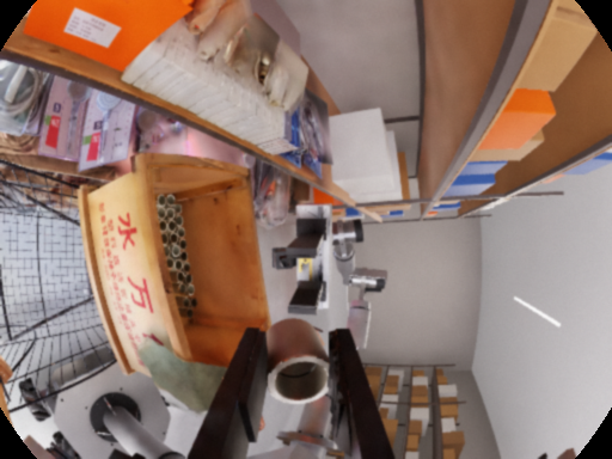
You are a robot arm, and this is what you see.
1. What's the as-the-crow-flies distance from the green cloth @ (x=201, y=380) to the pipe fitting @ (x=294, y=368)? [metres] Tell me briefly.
0.282 m
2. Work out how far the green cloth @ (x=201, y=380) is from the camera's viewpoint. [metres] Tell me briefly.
Looks like 0.302 m.
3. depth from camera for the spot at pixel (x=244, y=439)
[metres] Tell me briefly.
0.062 m from the camera.
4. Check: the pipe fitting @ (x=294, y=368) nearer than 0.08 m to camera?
no
